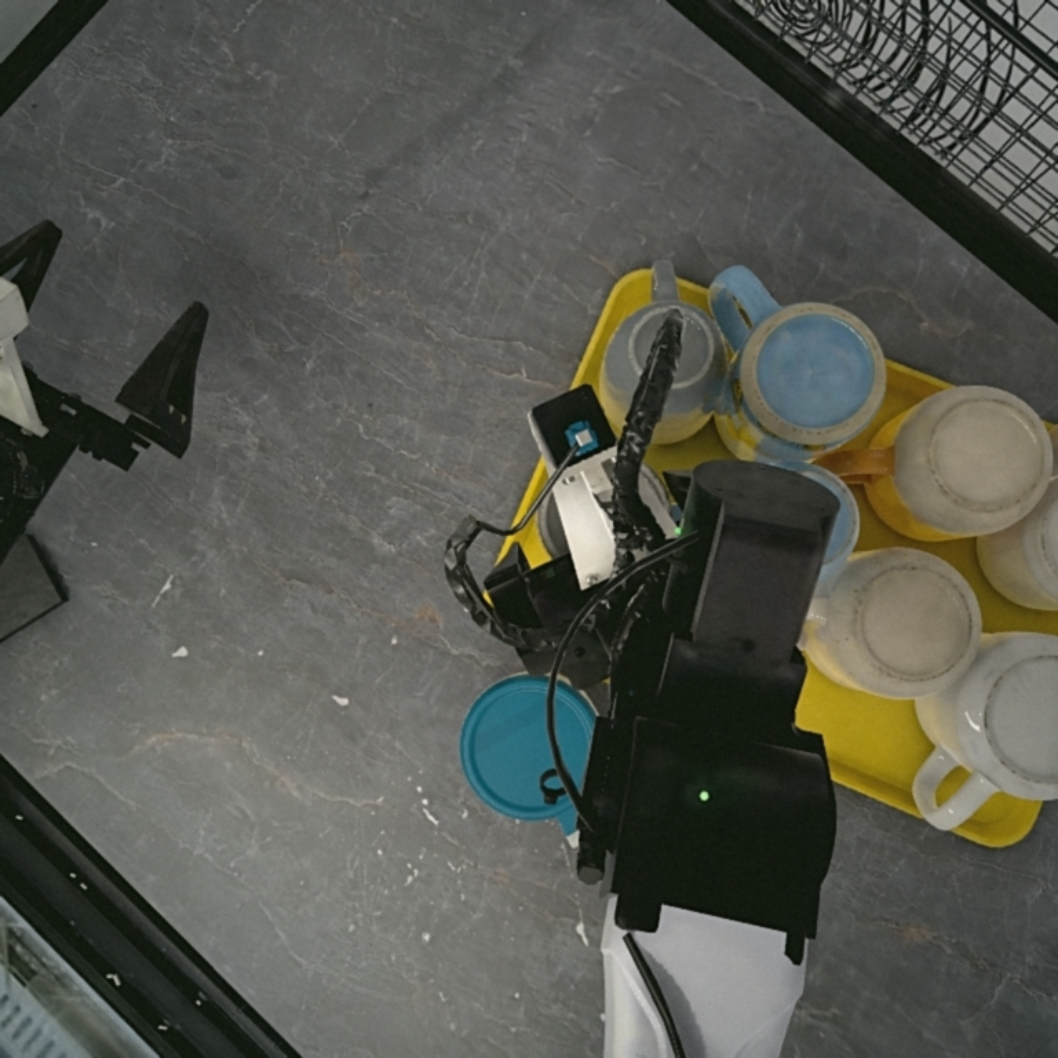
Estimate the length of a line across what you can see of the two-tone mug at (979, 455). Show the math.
Actual size: about 11.5 cm
Endpoints: (876, 513), (1041, 421)
Size in the image = sqrt((1041 - 876)^2 + (513 - 421)^2) = 189 px
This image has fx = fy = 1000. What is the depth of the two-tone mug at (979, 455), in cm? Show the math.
Depth = focal length * actual size / size in the image = 1000 * 11.5 / 189 = 60.8 cm
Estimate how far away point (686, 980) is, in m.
0.31
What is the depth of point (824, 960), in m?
0.65
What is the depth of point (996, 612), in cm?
65.6
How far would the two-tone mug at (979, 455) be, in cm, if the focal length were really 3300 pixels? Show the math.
Depth = focal length * actual size / size in the image = 3300 * 11.5 / 189 = 200.8 cm
